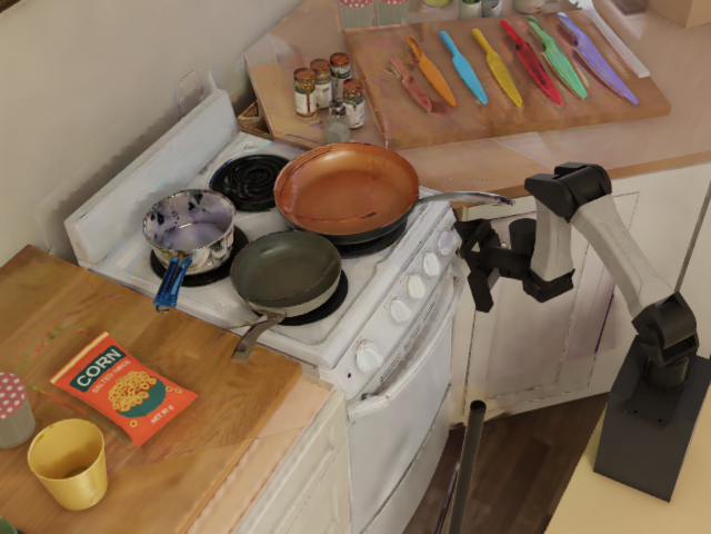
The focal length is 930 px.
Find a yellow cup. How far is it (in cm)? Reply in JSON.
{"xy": [64, 466], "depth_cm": 146.0}
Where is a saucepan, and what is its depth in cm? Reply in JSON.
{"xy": [190, 215], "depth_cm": 184.8}
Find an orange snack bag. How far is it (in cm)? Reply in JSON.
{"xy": [154, 395], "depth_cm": 155.0}
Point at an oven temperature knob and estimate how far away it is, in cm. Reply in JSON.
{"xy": [370, 350], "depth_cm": 168.1}
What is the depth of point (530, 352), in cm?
243.7
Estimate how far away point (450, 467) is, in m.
2.534
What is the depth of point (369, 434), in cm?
186.7
